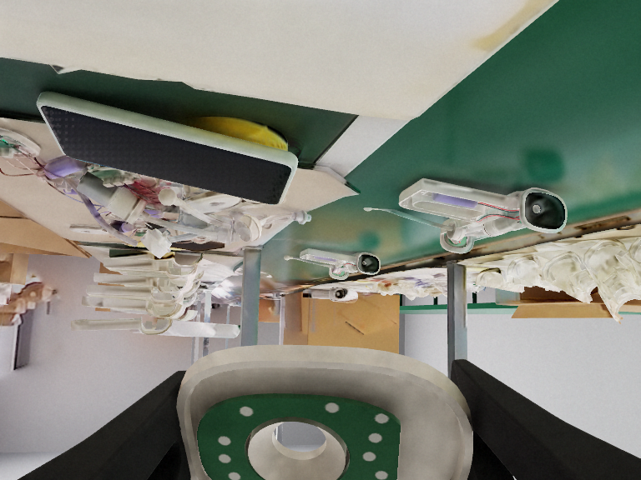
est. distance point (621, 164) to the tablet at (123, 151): 44.6 cm.
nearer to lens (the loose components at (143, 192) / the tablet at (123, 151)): The tablet.
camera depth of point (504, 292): 156.4 cm.
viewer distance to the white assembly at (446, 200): 55.8 cm.
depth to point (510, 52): 28.9 cm.
